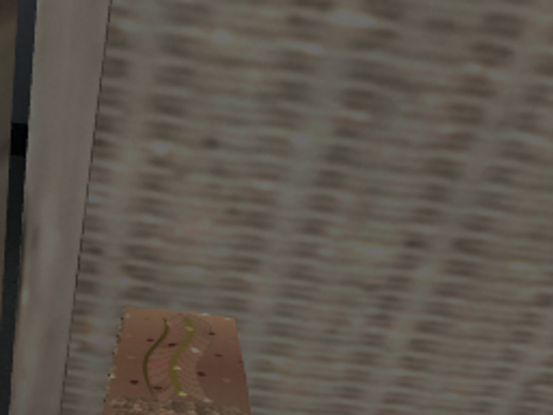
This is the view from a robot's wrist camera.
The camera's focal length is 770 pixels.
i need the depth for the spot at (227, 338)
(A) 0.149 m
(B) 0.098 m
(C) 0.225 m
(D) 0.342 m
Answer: C
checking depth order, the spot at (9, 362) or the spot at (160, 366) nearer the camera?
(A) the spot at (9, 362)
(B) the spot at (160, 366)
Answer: B
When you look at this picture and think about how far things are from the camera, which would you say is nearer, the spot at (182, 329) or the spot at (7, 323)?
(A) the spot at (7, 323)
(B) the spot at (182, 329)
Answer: B
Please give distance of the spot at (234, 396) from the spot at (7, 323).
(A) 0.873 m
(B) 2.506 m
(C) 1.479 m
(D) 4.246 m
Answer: C
